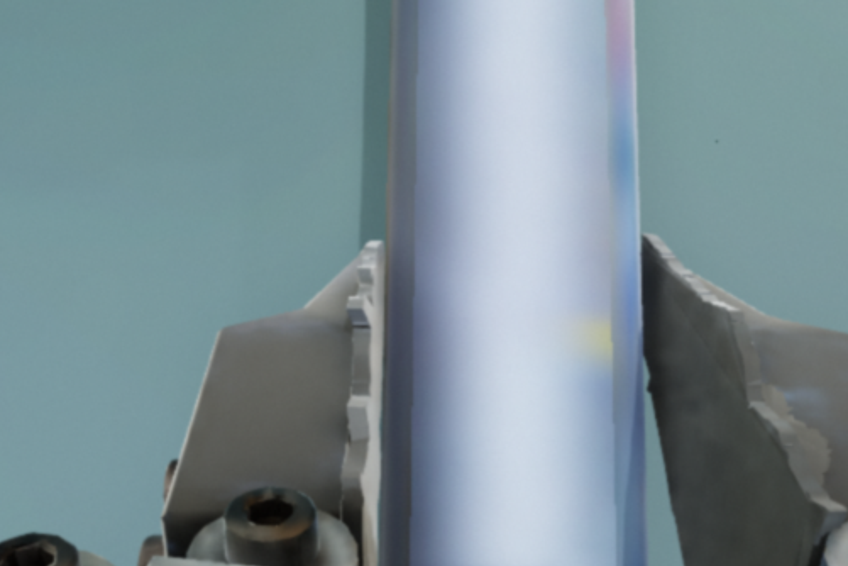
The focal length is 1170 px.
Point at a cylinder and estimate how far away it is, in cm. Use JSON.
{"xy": [552, 393], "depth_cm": 10.8}
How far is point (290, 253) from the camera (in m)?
0.155
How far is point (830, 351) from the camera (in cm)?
9.2
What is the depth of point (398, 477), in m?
0.113
